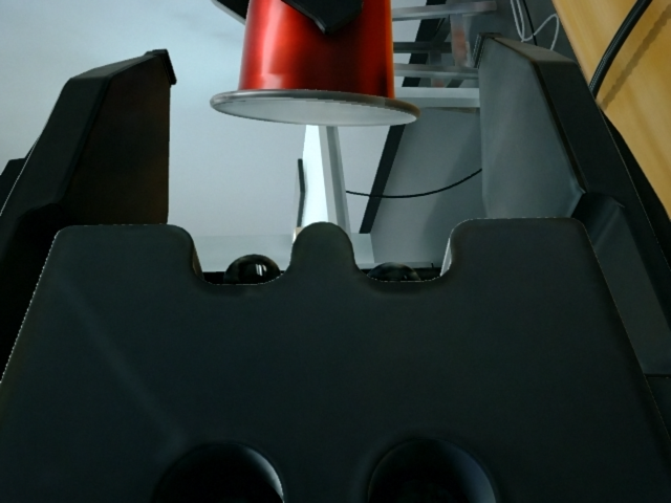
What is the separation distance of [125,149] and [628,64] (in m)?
0.321

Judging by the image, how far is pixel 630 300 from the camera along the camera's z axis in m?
0.061

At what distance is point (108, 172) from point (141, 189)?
0.040ft

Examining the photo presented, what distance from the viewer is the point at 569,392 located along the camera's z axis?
3.1 cm

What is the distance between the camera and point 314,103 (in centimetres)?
8.8

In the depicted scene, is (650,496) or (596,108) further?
(596,108)

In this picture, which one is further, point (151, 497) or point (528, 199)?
point (528, 199)

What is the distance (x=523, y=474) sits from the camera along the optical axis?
0.093ft

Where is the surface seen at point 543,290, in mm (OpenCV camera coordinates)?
(13, 2, 36)

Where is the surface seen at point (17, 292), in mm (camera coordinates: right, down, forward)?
(-34, 4, 61)

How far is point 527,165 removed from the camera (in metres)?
0.081

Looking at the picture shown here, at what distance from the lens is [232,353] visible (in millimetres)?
33

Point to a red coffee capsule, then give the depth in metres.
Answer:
[352, 77], 0.089 metres

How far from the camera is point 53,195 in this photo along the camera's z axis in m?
0.065

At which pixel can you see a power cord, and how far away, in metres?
(624, 28), 0.300 metres

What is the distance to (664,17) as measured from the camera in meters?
0.295

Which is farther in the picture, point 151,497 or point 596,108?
point 596,108

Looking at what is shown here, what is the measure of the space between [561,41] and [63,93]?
190.9 cm
